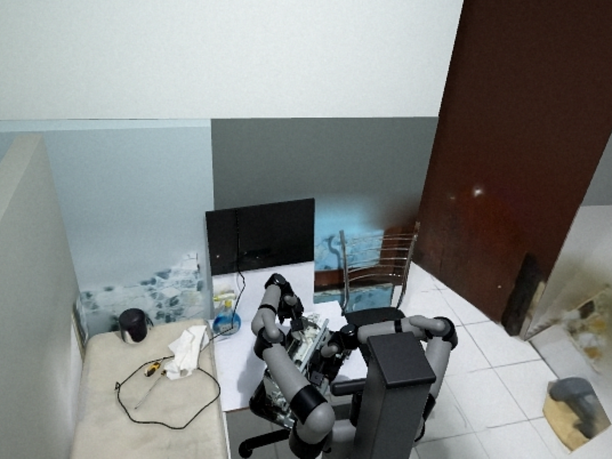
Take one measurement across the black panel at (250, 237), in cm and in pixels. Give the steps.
Real size ≈ 43.6 cm
Opposite edges: (207, 243), (313, 230)
Size in the image = √((313 − 207)² + (243 − 230)²) = 107 px
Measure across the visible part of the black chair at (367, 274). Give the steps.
Real size ≈ 29.5 cm
Opposite edges: (343, 275), (408, 274)
Size in the image = √((408 − 343)² + (275 − 274)²) = 65 px
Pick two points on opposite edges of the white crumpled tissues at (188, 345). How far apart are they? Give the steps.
Real size ≈ 23.8 cm
Opposite edges: (172, 380), (198, 325)
Size in the image = √((198 − 172)² + (380 − 325)²) = 61 px
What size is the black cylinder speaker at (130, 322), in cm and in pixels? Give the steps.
Real size ≈ 13.5 cm
Opposite edges: (121, 313), (144, 337)
Size in the image = √((144 − 121)² + (337 − 313)²) = 33 px
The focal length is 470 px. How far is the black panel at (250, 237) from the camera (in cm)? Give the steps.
Distance = focal length × real size / size in the image = 470 × 43.6 / 107 = 191.5 cm
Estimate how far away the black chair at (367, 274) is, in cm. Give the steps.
Distance = focal length × real size / size in the image = 470 × 29.5 / 65 = 213.3 cm
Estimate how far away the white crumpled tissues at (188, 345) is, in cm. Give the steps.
Distance = focal length × real size / size in the image = 470 × 23.8 / 61 = 183.4 cm
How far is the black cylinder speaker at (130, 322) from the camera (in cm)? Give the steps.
Distance = focal length × real size / size in the image = 470 × 13.5 / 33 = 192.3 cm
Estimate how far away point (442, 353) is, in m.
1.323
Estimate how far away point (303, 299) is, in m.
2.075
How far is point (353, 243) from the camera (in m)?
2.028
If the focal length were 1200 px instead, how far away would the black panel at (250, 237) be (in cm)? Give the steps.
Distance = focal length × real size / size in the image = 1200 × 43.6 / 107 = 489.0 cm
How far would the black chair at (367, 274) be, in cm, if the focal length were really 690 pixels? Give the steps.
Distance = focal length × real size / size in the image = 690 × 29.5 / 65 = 313.2 cm
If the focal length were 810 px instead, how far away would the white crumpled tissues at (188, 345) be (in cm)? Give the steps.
Distance = focal length × real size / size in the image = 810 × 23.8 / 61 = 316.0 cm
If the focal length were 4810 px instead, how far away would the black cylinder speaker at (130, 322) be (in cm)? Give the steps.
Distance = focal length × real size / size in the image = 4810 × 13.5 / 33 = 1967.7 cm
